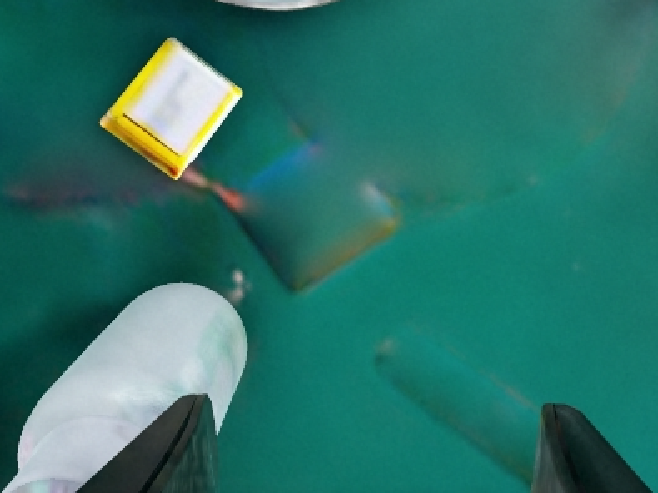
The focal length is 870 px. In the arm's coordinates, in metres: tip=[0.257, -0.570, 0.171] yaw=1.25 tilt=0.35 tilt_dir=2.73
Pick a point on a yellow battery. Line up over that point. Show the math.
Yellow battery: pixel (167, 114)
Spot straight below the gripper: (368, 226)
Offset right in the image ≈ -0.049 m
Offset up in the image ≈ 0.029 m
Image right, in the arm's axes = (cos(yaw), sin(yaw)) = (cos(1.25), sin(1.25)) = (0.315, 0.949)
Image up, in the arm's axes = (-sin(yaw), cos(yaw)) = (-0.949, 0.315)
Move = offset right * image right + offset up * image up = -0.049 * (0.315, 0.949) + 0.029 * (-0.949, 0.315) = (-0.043, -0.037) m
New position = tip + move = (0.257, -0.570) + (-0.043, -0.037) = (0.214, -0.607) m
Length of the move = sqrt((-0.043)^2 + (-0.037)^2) = 0.057 m
Lined up already (within 0.02 m)? 0.057 >= 0.02, so no
